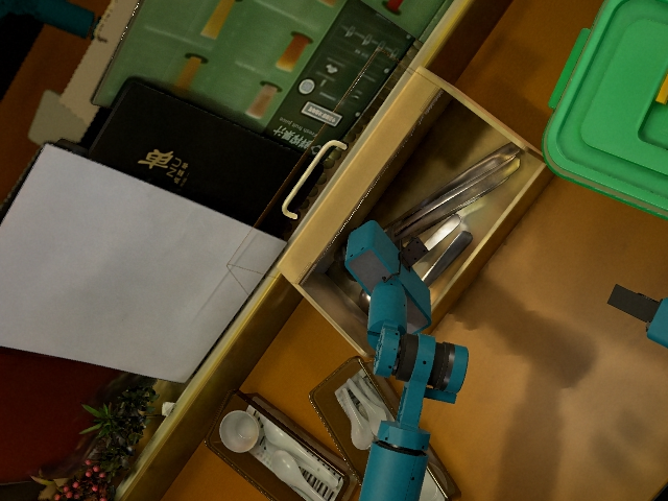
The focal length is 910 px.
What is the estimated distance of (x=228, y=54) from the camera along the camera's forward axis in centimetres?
120.8

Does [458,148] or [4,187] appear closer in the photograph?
[4,187]

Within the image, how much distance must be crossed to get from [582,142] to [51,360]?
815 mm

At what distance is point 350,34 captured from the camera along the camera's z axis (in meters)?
1.278

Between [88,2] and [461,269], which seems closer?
[88,2]

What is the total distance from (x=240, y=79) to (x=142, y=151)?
0.170 metres

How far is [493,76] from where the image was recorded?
53.51 inches

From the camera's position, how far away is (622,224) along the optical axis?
1.238 meters

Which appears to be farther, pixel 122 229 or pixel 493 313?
pixel 493 313

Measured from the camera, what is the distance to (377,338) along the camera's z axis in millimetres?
1093

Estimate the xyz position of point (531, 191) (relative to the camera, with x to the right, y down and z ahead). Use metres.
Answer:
(0.277, -0.083, 1.271)

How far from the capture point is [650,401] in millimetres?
1196

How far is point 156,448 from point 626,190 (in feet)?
2.856

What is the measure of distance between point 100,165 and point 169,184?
11.8cm

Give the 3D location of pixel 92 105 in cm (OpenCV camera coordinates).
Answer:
(-29.9, -17.9, 112.2)

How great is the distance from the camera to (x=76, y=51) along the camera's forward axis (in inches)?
41.50

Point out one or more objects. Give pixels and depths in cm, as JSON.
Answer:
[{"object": "metal utensil", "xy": [493, 161], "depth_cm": 132.4}, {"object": "artificial green plants", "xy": [139, 419], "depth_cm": 148.9}]

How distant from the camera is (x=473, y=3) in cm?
128.4
